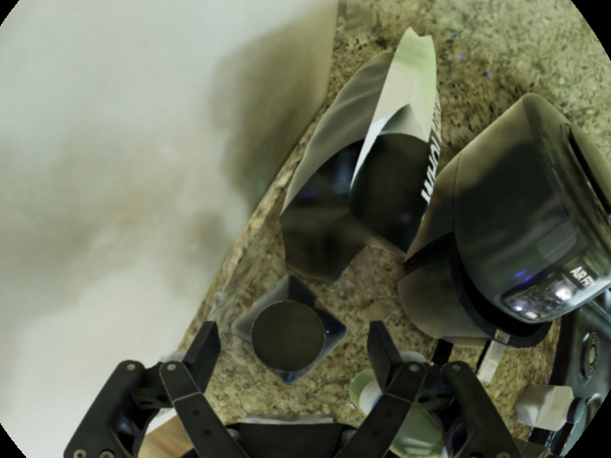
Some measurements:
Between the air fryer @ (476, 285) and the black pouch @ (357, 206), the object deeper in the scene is the air fryer.
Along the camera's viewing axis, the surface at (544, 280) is 15.8 centimetres out.
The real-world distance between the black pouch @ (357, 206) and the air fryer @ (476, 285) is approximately 21.2 centimetres.
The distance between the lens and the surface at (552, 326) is 37.2 centimetres.
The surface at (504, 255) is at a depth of 19.1 centimetres.
